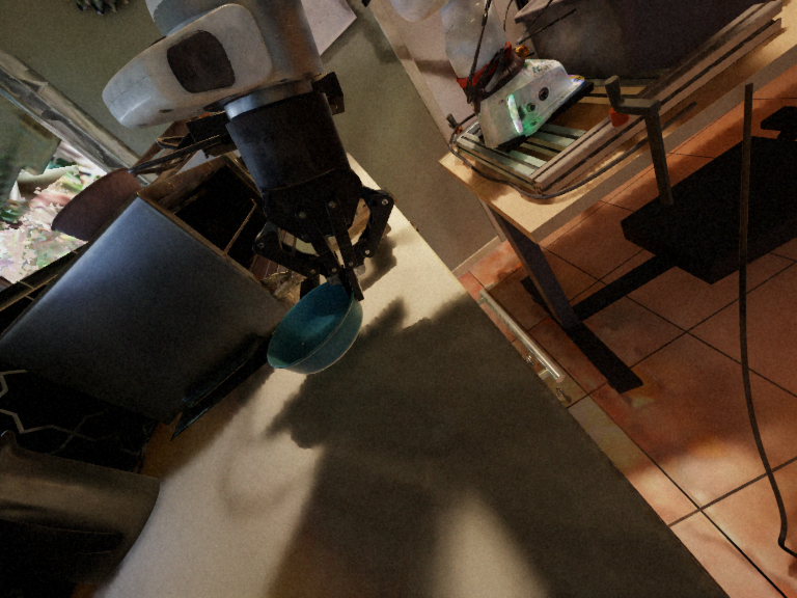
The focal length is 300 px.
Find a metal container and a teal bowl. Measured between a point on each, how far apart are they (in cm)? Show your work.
Metal container: at (53, 505), depth ≈ 33.8 cm
Teal bowl: at (330, 313), depth ≈ 36.8 cm
Difference across the image ≈ 37.2 cm
Depth difference = 36.8 - 33.8 = 3.0 cm
Straight-line distance = sqrt(difference across the image^2 + depth difference^2) = sqrt(37.2^2 + 3.0^2) = 37.3 cm
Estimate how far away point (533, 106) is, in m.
0.630
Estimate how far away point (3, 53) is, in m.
0.984
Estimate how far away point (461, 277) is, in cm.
182.4
